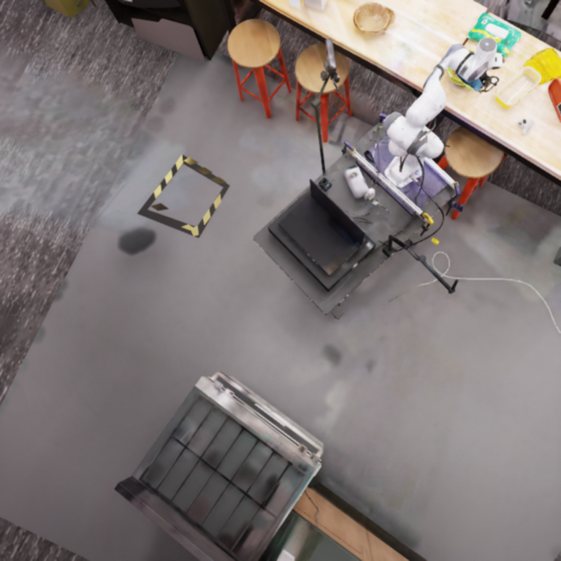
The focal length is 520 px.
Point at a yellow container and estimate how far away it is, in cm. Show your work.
Position in the image: (527, 85)
Edge pixels: (498, 103), (536, 71)
Apparent size = √((536 − 498)² + (103 − 71)²) = 50 px
Real size ≈ 24.9 cm
Distance from the camera = focal length × real size / apparent size = 520 × 24.9 / 50 = 259.0 cm
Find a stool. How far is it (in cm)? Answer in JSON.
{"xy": [263, 41], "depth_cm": 332.6}
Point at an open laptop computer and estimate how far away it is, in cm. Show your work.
Position in the image: (334, 241)
Edge pixels: (298, 205), (349, 257)
Apparent size = √((349 − 298)² + (257 − 205)²) = 73 px
Real size ≈ 40.0 cm
Distance from the camera = focal length × real size / apparent size = 520 × 40.0 / 73 = 284.9 cm
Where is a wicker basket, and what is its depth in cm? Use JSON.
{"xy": [374, 15], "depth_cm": 290.4}
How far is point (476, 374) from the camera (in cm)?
347.4
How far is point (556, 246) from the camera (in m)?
3.569
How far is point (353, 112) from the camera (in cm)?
387.9
